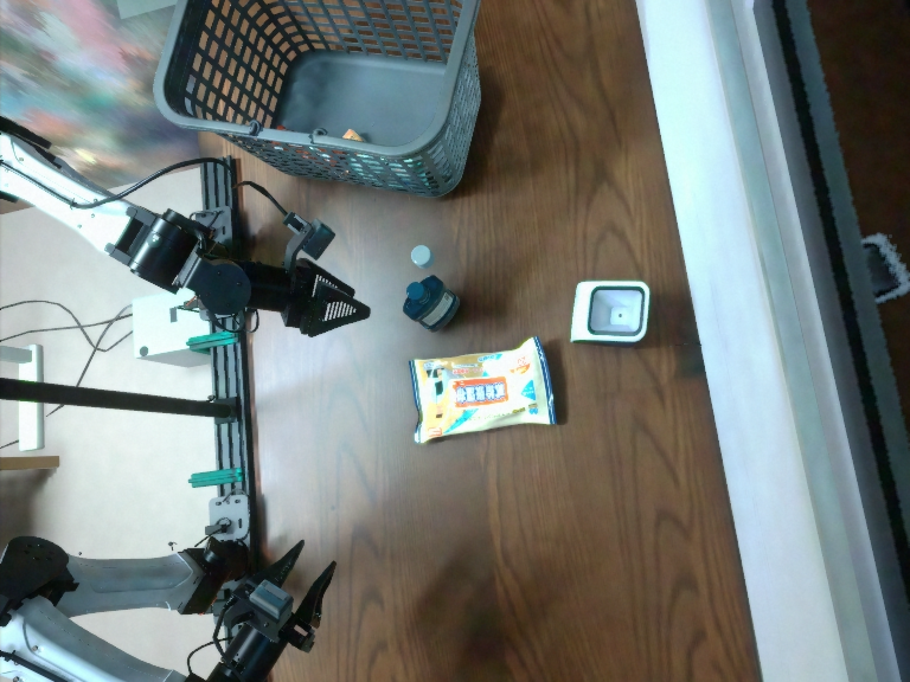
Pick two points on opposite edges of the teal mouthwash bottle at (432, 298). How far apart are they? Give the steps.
True size: about 6.8 cm
Edges: (412, 319), (445, 286)
Size in the image = sqrt((445 - 412)^2 + (319 - 286)^2) = 47 px
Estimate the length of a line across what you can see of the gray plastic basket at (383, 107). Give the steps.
True size: about 49.9 cm
Edges: (154, 98), (480, 98)
Size in the image = 480 - 154 = 326 px
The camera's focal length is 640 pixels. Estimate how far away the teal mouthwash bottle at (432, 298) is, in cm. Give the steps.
Depth = focal length * true size / size in the image = 640 * 6.8 / 47 = 92.6 cm
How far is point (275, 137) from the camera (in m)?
0.859
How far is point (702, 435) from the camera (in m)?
0.942
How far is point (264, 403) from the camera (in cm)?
109.8
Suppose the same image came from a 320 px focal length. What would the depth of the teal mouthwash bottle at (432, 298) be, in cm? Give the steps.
Depth = focal length * true size / size in the image = 320 * 6.8 / 47 = 46.3 cm
